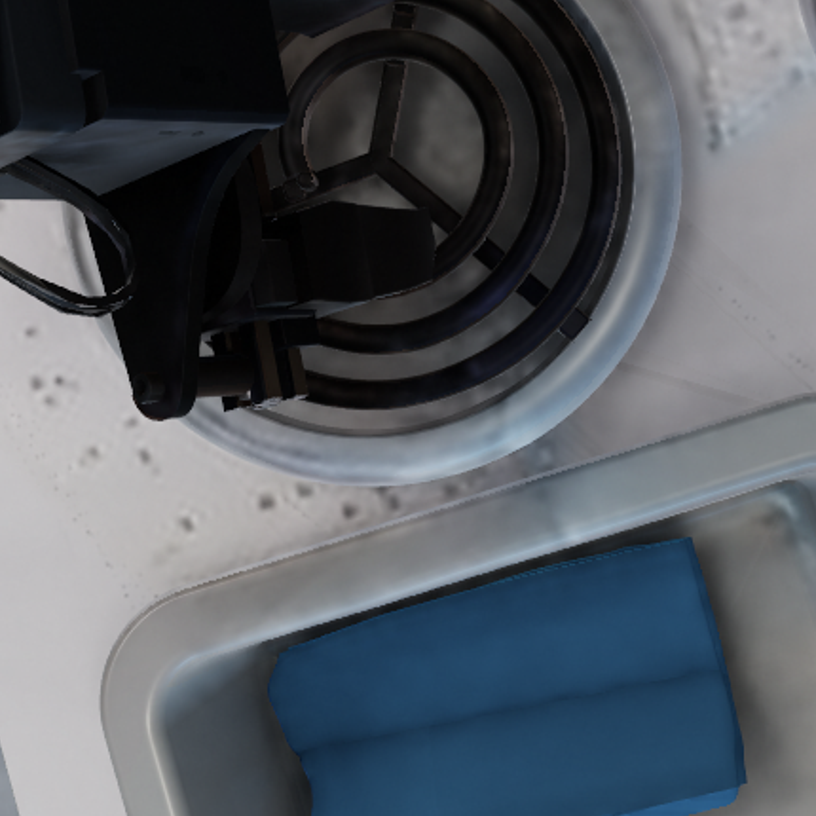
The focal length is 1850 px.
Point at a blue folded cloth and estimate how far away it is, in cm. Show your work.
Position in the image: (418, 750)
Edges: (309, 783), (724, 661)
Apparent span = √((724 − 309)² + (783 − 661)²) = 433 px
Physical span ≈ 10.4 cm
Distance = focal length × physical span ÷ apparent span = 1850 × 10.4 ÷ 433 = 44.4 cm
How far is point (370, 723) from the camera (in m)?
0.450
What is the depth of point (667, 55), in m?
0.403
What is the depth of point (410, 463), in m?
0.388
